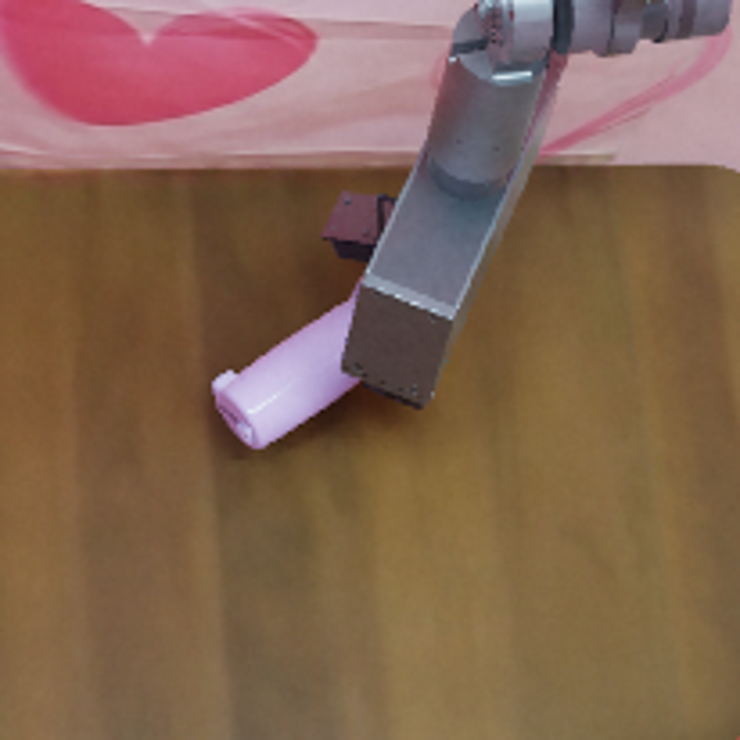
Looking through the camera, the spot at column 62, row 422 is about 5.6 ft away.
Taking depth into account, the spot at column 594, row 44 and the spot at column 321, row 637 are 1.2 ft apart.
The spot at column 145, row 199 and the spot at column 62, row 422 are 0.4 ft apart.
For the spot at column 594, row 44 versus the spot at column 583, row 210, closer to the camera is the spot at column 594, row 44.
